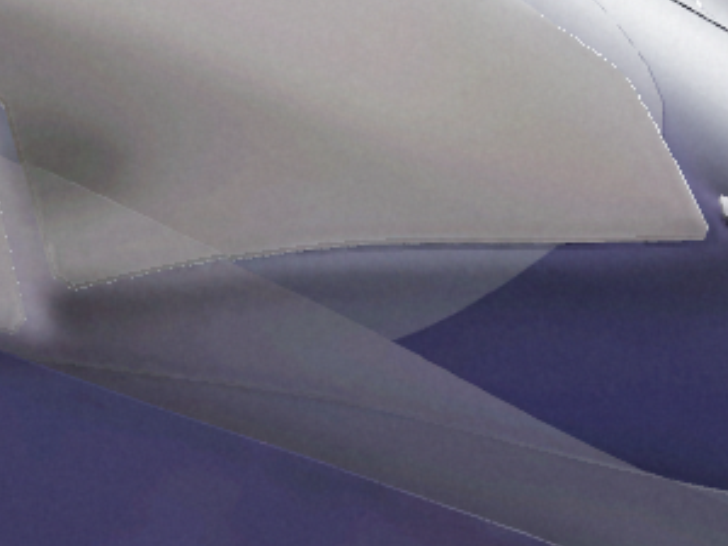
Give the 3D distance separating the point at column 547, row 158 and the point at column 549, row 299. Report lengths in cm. 3.1 cm
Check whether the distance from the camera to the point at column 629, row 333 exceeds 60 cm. no
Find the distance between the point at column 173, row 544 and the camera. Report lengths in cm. 20.7 cm
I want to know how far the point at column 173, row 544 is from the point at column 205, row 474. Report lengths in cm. 1.3 cm
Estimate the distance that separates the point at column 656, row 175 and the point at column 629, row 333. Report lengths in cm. 3.9 cm
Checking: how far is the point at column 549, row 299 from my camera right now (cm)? 25.1 cm
